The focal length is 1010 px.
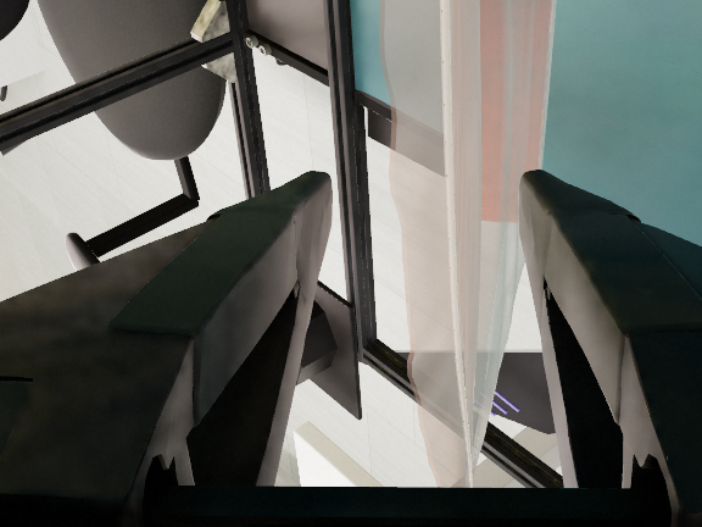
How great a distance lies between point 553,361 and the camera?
0.462ft

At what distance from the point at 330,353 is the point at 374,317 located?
69 millimetres

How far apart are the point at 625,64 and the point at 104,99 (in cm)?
44.9

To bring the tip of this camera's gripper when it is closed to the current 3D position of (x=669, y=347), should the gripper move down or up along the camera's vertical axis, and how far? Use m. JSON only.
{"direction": "down", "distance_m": 0.018}

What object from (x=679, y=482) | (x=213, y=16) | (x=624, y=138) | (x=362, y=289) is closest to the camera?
(x=679, y=482)

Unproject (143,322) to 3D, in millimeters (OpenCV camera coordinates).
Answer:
(-20, 6, 98)

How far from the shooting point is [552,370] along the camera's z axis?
5.60 inches

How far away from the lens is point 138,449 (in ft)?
0.276

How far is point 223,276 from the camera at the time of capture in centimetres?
11.2

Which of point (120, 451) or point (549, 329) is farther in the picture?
point (549, 329)

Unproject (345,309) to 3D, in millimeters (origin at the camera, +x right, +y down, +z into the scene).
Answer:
(-5, 44, 959)

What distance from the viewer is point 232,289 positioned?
0.109 metres

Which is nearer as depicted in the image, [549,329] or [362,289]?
[549,329]

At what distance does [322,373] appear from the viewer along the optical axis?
1.069 metres

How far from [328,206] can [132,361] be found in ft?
0.250

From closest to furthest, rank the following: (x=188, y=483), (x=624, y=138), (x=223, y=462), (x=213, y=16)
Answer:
(x=188, y=483), (x=223, y=462), (x=624, y=138), (x=213, y=16)

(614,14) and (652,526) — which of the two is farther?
(614,14)

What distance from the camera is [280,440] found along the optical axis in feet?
0.461

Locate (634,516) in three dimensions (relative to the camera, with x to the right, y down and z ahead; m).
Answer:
(0.025, 0.022, 0.088)

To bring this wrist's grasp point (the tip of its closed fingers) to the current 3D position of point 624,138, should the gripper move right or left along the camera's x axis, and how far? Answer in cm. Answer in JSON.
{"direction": "right", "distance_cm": 15.5}

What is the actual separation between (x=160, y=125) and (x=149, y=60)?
97.5 cm

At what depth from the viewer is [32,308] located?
102mm

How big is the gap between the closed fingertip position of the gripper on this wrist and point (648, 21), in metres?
0.441

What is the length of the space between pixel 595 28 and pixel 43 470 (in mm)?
556

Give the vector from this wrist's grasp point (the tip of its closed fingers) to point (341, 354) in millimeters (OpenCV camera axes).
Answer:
(-21, 101, 848)

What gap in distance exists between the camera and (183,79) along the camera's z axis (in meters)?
1.672

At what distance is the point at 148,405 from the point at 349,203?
78.9 centimetres
